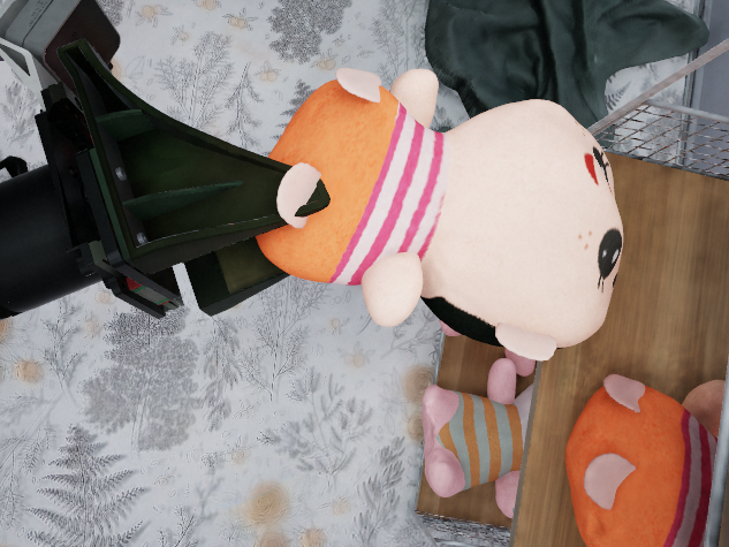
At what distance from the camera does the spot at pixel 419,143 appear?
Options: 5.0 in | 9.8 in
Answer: 9.8 in
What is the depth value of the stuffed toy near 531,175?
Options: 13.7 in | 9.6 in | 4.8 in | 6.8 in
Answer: 9.6 in
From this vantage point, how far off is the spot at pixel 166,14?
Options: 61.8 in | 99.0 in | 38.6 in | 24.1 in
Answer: 24.1 in
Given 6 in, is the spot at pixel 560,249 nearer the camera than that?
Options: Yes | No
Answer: No
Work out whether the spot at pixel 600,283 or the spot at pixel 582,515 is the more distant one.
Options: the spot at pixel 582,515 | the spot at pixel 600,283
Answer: the spot at pixel 582,515
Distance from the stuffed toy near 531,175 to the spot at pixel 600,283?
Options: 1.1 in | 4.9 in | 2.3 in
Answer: 2.3 in
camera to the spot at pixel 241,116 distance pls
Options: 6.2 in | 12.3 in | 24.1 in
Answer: 24.1 in
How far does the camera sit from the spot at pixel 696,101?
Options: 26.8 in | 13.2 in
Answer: 26.8 in
